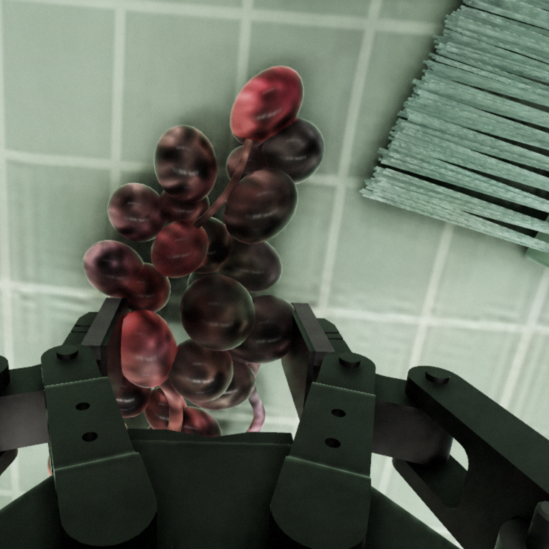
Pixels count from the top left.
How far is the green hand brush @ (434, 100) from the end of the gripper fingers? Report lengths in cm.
The green hand brush @ (434, 100) is located 9.9 cm from the end effector's fingertips.
